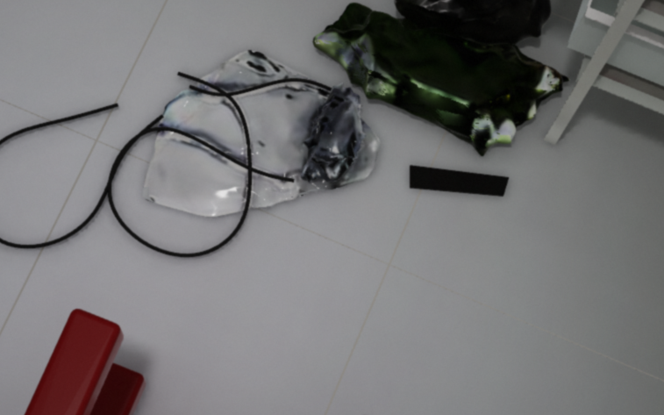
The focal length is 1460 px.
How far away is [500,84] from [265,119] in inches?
9.75

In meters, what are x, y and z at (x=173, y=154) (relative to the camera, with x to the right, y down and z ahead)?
(-0.165, -0.055, 1.519)

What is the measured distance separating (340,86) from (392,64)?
2.45 inches

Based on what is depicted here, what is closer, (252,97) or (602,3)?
(602,3)

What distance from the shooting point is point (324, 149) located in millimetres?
1496

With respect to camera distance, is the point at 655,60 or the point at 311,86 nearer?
the point at 655,60

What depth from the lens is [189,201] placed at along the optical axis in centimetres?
150.7

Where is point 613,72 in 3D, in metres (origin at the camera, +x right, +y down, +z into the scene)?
(0.268, -0.129, 1.388)

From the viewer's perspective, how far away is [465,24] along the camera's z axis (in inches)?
59.60

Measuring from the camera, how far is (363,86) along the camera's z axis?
1524 mm

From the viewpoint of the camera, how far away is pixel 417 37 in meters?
1.514

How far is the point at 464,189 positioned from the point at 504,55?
145 mm

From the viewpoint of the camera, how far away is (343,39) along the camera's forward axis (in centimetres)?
152.3

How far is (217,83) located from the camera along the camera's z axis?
154.2 cm

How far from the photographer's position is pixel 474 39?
4.998 ft

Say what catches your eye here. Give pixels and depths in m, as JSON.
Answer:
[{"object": "clear bag", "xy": [214, 126], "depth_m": 1.526}, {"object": "black strip", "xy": [495, 186], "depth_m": 1.531}, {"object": "dark green bag", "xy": [481, 74], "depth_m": 1.505}]

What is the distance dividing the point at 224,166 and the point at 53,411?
1.392 feet
